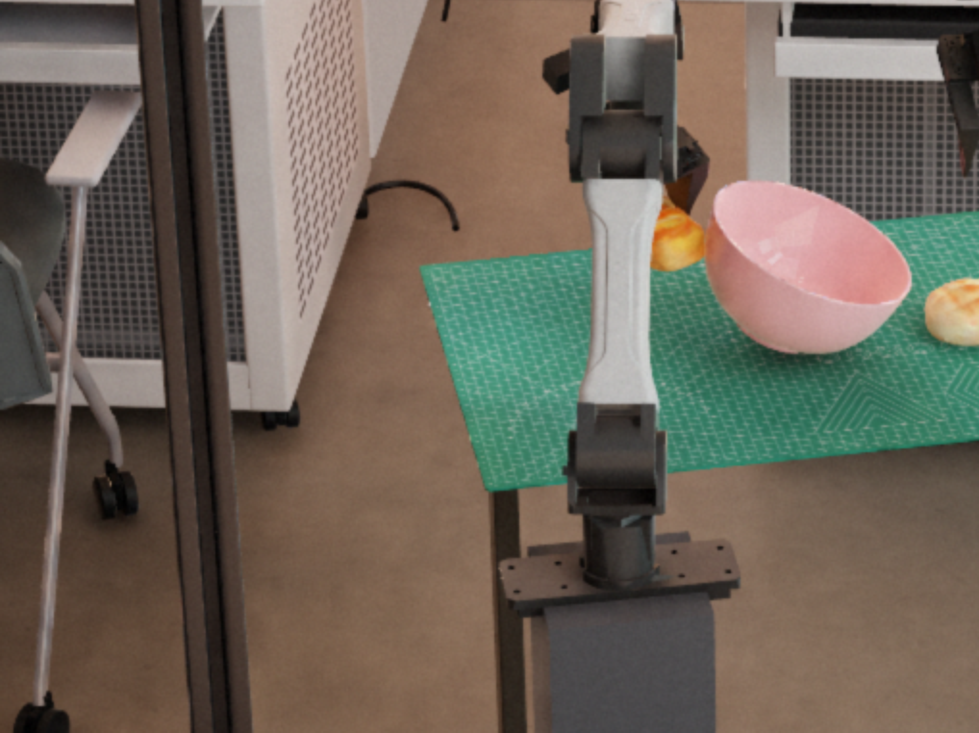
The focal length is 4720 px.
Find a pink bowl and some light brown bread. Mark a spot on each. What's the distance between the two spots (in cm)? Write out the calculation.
Pink bowl: pixel (795, 295), depth ~ 430.4 cm
Light brown bread: pixel (949, 318), depth ~ 441.0 cm
Gap across the image ~ 14.9 cm
Depth gap = 441.0 - 430.4 = 10.6 cm
Total distance = sqrt(gap across the image**2 + depth gap**2) = sqrt(14.9**2 + 10.6**2) = 18.3 cm
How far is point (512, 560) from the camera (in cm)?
402.1
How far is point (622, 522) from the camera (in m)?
3.951
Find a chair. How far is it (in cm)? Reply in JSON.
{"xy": [108, 122], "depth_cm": 519.4}
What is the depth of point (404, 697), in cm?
527.1
